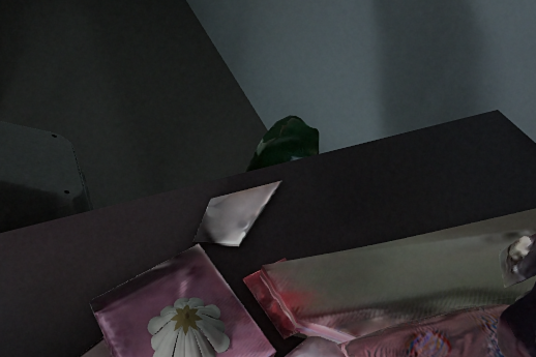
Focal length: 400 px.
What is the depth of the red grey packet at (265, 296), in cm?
38.3
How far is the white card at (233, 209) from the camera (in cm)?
46.0
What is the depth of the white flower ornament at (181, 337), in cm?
30.8
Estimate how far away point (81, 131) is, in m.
1.445
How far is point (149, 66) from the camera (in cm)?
177.9
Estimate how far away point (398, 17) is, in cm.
88.8
